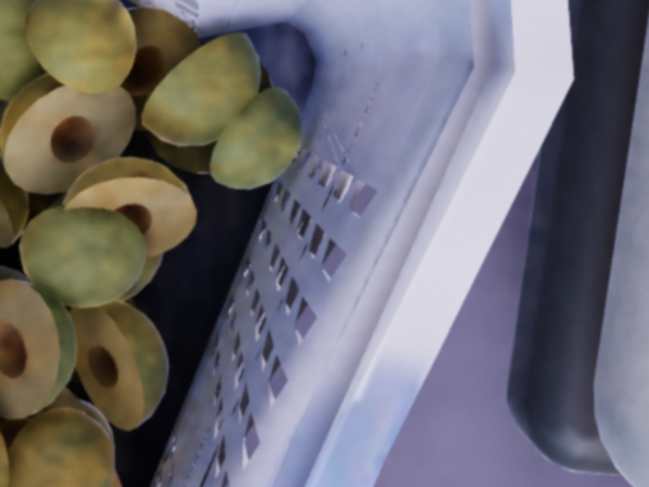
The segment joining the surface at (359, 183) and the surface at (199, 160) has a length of 16.9cm.
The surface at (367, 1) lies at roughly 33.1cm from the camera.
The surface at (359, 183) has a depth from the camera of 30.1cm.
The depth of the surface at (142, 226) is 42.4cm.
